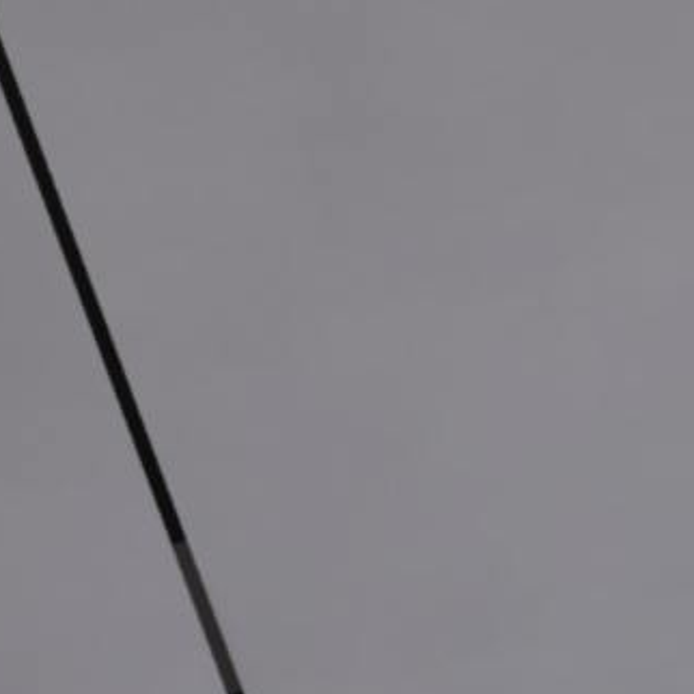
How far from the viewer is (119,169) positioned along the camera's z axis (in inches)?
18.56

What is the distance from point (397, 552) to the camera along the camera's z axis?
1.608 ft

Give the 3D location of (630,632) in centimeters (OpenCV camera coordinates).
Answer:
(7.1, 7.2, 50.1)

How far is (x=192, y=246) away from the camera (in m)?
0.48

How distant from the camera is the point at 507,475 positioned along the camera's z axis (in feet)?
1.61

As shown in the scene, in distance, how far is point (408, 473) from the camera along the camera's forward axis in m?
0.49

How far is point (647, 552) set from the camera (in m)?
0.50

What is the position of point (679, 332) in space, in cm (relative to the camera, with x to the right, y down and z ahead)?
(8.4, -0.3, 49.5)

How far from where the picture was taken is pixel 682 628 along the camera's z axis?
1.649ft

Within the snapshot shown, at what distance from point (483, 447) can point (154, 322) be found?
0.09 m

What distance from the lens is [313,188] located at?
47.8cm

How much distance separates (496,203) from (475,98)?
2.7 cm

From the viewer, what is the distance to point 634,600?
0.50m

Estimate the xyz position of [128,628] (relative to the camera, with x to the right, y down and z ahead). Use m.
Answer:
(-0.052, 0.066, 0.483)

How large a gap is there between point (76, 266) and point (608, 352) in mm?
132
